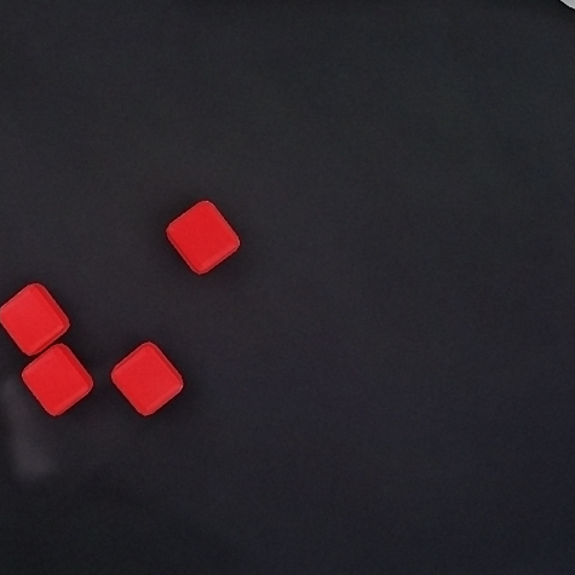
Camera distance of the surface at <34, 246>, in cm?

12.0 centimeters or so.

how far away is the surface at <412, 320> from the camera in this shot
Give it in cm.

13.5 centimeters, roughly.

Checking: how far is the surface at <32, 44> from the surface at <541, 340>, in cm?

I'd say 13.9 centimeters.

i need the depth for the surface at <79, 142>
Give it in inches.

Close to 4.8 inches.

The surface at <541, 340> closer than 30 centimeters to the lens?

Yes

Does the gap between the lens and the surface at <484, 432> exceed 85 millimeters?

Yes

